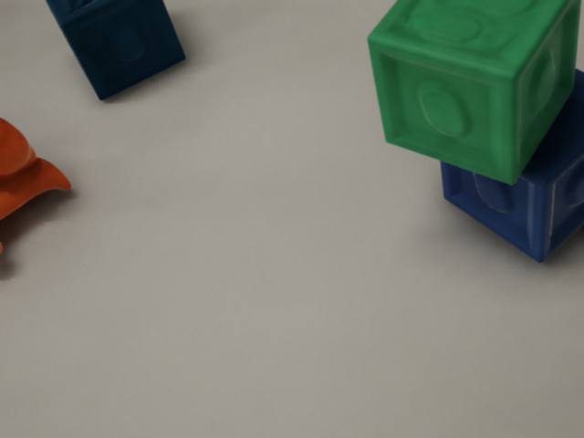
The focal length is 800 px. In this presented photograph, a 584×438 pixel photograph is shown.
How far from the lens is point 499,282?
326 millimetres

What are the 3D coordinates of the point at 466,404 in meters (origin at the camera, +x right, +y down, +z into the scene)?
(0.065, 0.069, 0.298)

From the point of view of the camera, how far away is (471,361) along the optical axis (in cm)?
30.7

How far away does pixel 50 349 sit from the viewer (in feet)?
1.153

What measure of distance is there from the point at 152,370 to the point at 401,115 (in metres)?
0.147

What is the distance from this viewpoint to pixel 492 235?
0.340m

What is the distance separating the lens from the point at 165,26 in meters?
0.431

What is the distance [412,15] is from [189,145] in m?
0.170

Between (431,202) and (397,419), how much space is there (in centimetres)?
10.3

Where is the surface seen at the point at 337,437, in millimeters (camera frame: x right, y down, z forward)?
(17, 82, 300)

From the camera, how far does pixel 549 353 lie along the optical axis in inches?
11.93

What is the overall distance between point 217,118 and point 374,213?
0.355 feet

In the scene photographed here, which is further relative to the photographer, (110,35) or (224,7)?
(224,7)

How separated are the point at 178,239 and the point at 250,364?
0.255 feet

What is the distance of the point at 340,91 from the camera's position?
1.349 feet

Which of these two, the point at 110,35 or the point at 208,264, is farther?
the point at 110,35

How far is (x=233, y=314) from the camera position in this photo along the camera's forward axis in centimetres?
34.3

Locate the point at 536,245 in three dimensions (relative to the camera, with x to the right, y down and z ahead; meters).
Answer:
(0.097, 0.011, 0.318)

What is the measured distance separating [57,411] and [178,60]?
0.208 metres

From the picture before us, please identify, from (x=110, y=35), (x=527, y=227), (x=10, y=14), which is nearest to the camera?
(x=527, y=227)

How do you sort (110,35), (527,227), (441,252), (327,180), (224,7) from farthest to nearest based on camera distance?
(224,7) > (110,35) > (327,180) > (441,252) > (527,227)

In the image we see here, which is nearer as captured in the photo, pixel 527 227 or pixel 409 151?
pixel 527 227

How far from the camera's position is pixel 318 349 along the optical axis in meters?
0.324
